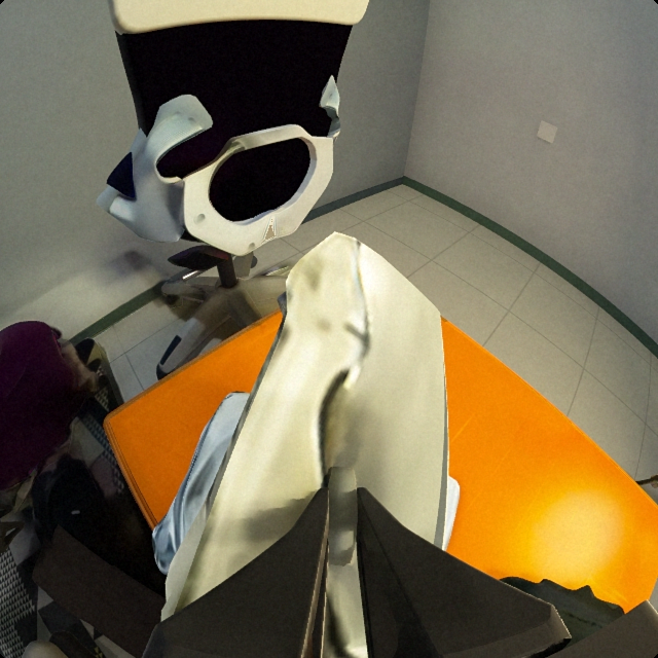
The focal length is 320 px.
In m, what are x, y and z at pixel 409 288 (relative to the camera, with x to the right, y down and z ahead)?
(0.051, -0.025, 0.194)

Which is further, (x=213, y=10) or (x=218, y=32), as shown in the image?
(x=218, y=32)

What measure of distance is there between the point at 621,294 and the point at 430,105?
4.605ft

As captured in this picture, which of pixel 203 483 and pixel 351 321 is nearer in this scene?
pixel 351 321

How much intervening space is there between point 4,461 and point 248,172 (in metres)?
0.893

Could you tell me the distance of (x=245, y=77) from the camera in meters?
0.333

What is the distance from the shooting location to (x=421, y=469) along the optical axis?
0.401 feet

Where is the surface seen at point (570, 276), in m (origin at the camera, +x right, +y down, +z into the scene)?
(1.232, -0.271, 1.290)

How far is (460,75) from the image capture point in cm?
115.2

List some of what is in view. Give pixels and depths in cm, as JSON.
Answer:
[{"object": "office chair", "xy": [252, 85], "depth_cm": 35.1}]

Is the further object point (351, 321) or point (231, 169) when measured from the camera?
point (231, 169)

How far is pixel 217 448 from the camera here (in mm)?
254

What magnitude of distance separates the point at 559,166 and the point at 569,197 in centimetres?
15.7

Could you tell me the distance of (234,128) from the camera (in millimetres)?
390

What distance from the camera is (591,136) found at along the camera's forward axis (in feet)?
2.821

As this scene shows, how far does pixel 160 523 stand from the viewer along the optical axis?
9.67 inches

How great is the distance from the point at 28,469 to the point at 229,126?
0.899 meters

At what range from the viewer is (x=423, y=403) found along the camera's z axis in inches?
5.67
